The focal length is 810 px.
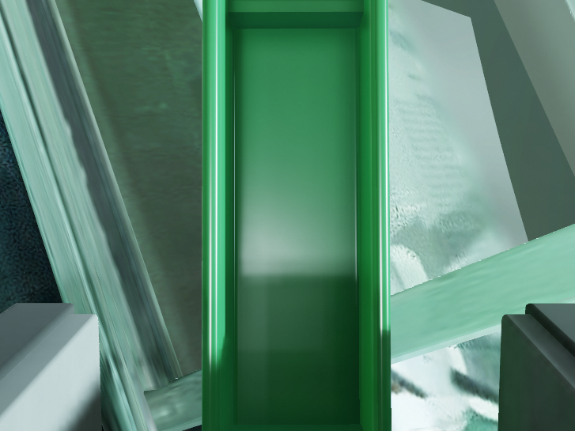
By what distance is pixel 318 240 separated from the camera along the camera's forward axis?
0.110 meters

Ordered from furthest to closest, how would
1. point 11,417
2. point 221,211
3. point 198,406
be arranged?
point 198,406
point 221,211
point 11,417

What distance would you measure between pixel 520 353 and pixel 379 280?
17 millimetres

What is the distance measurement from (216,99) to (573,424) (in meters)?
0.050

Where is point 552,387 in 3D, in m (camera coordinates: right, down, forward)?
(0.024, 0.015, 0.072)

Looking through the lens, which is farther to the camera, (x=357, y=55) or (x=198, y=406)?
(x=198, y=406)

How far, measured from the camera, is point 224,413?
97 mm

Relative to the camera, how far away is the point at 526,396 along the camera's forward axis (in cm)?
8.1

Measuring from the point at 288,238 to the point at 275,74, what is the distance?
0.073 ft

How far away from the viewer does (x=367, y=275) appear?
9.9 cm

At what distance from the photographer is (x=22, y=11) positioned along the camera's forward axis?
0.381m

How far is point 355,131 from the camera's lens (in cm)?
11.0

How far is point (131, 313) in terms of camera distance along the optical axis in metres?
0.357

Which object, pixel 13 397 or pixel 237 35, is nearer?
pixel 13 397

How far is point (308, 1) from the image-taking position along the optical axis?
102 millimetres

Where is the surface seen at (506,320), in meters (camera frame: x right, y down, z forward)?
(0.024, 0.011, 0.088)

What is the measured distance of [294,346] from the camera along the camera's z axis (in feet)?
0.360

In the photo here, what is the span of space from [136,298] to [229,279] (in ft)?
0.849

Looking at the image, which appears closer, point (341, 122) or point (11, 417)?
point (11, 417)

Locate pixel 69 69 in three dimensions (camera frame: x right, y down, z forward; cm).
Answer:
(-10.0, -6.7, 37.4)

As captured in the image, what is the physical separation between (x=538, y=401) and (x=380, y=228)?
25mm

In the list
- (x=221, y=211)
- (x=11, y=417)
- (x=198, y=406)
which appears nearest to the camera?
(x=11, y=417)
